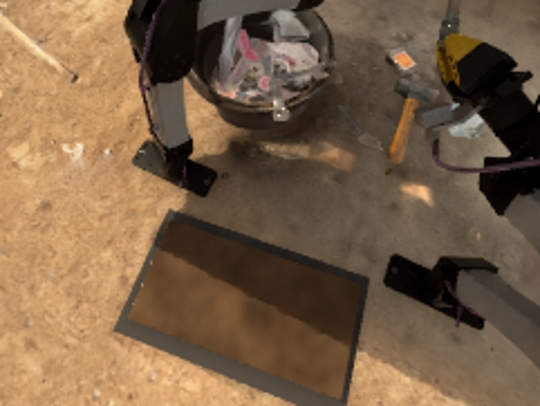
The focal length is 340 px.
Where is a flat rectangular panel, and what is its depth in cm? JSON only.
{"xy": [245, 371], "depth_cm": 63.0}
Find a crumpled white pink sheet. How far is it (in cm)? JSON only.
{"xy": [301, 54], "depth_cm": 85.5}
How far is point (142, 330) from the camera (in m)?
0.66
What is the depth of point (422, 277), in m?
0.68
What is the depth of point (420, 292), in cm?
67.9
